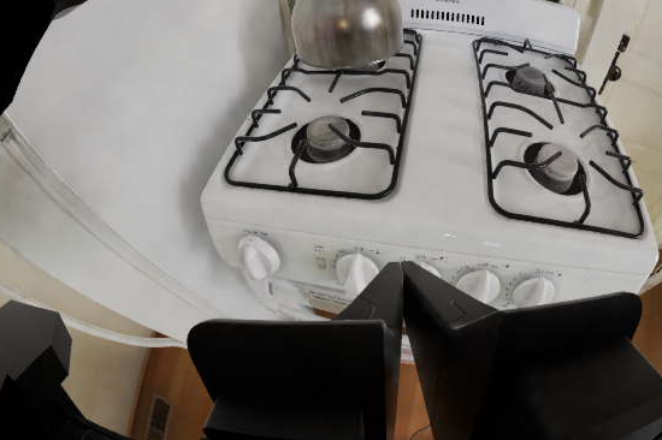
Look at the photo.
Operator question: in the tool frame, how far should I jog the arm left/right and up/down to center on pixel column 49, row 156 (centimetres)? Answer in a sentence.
Move the gripper 34.1 cm to the left and 6.1 cm up.

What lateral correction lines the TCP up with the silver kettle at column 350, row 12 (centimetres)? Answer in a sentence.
The side offset from the fingertips to the silver kettle at column 350, row 12 works out to 3.9 cm to the left.

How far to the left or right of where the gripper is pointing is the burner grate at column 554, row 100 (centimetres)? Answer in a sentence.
I need to move sideways to line up with the burner grate at column 554, row 100, and the move is 26.5 cm to the right.

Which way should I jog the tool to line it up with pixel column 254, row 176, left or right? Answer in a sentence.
In the photo, pixel column 254, row 176 is found to the left of the gripper.

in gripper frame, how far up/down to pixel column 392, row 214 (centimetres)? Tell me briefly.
The gripper should go 4.1 cm down.

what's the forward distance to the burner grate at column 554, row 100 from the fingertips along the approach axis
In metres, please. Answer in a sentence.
Measured along the approach axis, the fingertips are short of the burner grate at column 554, row 100 by 0.325 m.

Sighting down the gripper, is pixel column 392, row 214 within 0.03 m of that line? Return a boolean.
false

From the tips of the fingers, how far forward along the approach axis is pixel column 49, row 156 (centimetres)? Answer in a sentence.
In the pointing direction, the distance still to close between the jaws and pixel column 49, row 156 is 10.3 cm.

